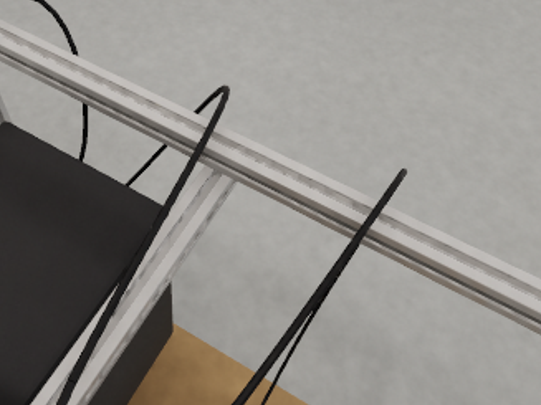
Input: How far is the point at 465,23 from me, looking through this camera in mm?
Output: About 1279 mm.
Input: How far is the point at 311,301 from me, looking through this camera in mm?
Output: About 242 mm.
Input: How far is the point at 55,5 from me, looking through this camera in mm?
Output: About 1143 mm.
